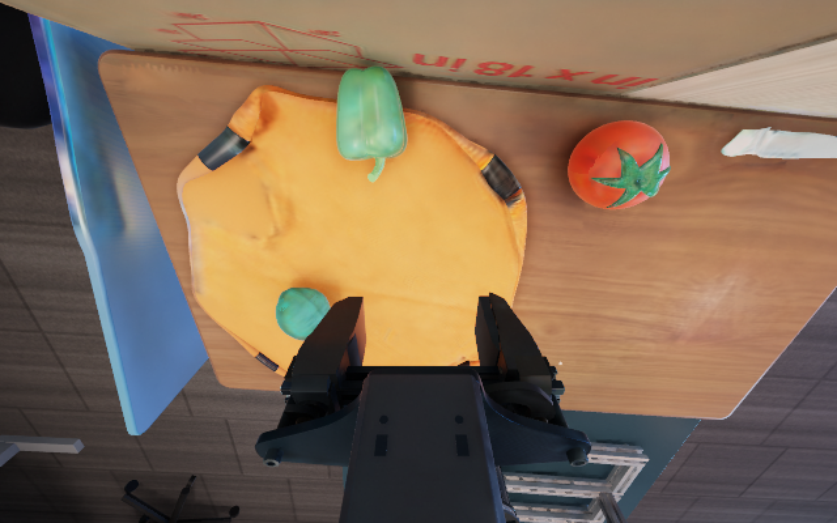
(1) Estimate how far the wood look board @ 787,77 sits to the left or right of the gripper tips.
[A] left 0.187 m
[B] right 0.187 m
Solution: [B]
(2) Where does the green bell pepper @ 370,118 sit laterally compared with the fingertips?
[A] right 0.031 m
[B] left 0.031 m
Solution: [B]
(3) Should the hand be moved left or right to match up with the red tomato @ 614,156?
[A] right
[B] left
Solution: [A]
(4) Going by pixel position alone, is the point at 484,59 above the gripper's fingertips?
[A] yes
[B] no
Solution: [A]
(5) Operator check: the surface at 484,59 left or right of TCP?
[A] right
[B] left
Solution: [A]
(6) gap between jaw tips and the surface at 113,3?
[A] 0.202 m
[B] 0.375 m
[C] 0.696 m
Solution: [A]
